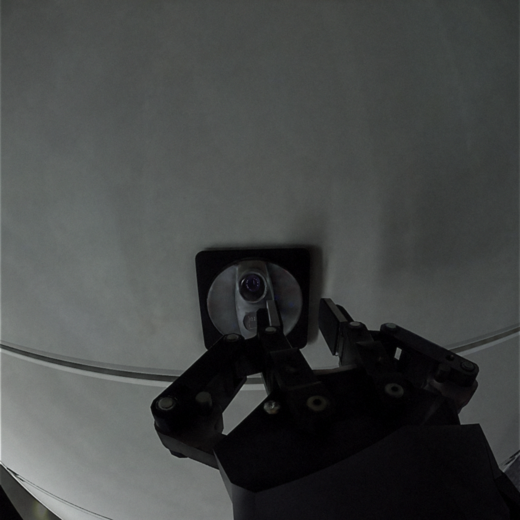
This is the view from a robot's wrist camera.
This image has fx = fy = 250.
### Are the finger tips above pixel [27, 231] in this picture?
no

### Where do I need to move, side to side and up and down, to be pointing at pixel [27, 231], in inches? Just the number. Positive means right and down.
[-10.2, -2.3]

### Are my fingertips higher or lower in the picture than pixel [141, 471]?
higher

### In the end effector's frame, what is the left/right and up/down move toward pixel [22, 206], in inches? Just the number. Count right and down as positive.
[-10.5, -3.3]

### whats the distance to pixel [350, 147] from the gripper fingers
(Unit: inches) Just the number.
5.1

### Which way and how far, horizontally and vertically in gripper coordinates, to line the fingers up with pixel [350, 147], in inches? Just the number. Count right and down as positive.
[1.8, -4.6]

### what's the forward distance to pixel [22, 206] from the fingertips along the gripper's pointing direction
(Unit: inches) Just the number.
1.6

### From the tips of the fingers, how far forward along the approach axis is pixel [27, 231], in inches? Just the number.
1.5

